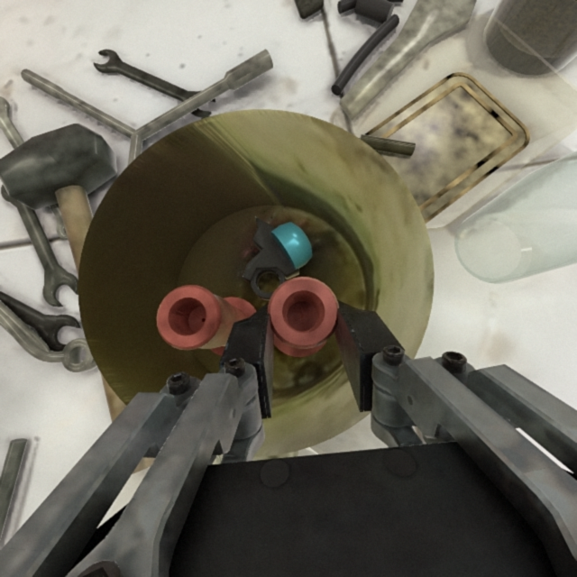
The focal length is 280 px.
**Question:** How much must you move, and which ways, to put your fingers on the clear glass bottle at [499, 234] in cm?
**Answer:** Right 12.2 centimetres, then up 2.8 centimetres, then forward 4.1 centimetres.

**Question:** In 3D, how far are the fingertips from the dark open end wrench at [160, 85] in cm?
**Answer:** About 25.0 centimetres.

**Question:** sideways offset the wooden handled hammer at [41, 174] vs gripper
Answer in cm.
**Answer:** Left 18.5 centimetres.

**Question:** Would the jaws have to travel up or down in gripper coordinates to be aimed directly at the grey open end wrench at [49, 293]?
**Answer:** Down.

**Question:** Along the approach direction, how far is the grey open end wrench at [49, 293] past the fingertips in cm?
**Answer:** About 8.1 centimetres.

